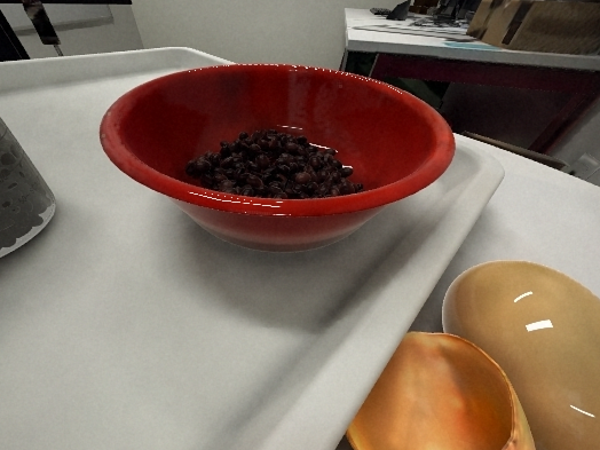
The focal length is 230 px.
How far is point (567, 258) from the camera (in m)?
0.14
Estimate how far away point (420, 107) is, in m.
0.12
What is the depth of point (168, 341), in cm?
9.0
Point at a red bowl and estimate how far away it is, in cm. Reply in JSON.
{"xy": [174, 120], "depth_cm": 14.3}
